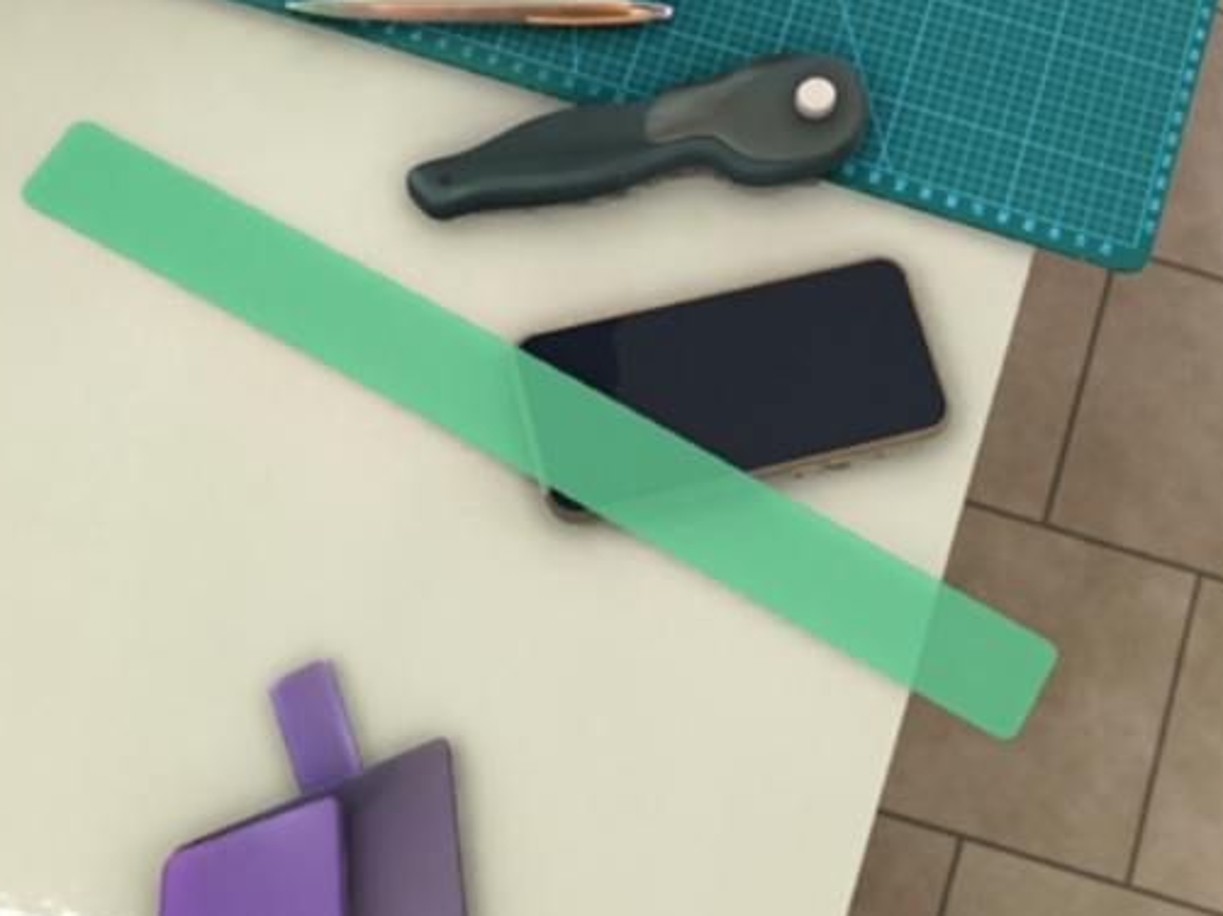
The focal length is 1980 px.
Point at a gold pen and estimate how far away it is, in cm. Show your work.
Position in the image: (473, 8)
Opposite edges: (302, 9), (672, 9)
Apparent size = 672 - 302 = 370 px
Real size ≈ 13.8 cm
Distance = focal length · real size / apparent size = 1980 · 13.8 / 370 = 73.8 cm
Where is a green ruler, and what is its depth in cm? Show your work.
Position in the image: (875, 588)
Opposite edges: (50, 153), (1037, 696)
Apparent size = √((1037 - 50)² + (696 - 153)²) = 1127 px
Real size ≈ 40.5 cm
Distance = focal length · real size / apparent size = 1980 · 40.5 / 1127 = 71.2 cm
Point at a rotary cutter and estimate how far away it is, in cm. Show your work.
Position in the image: (736, 137)
Opposite edges: (409, 193), (869, 101)
Apparent size = √((869 - 409)² + (193 - 101)²) = 469 px
Real size ≈ 17.1 cm
Distance = focal length · real size / apparent size = 1980 · 17.1 / 469 = 72.2 cm
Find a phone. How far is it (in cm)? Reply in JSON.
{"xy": [836, 373], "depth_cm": 70.9}
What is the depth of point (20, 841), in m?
0.640
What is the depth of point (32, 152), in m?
0.722
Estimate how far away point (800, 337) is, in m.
0.713
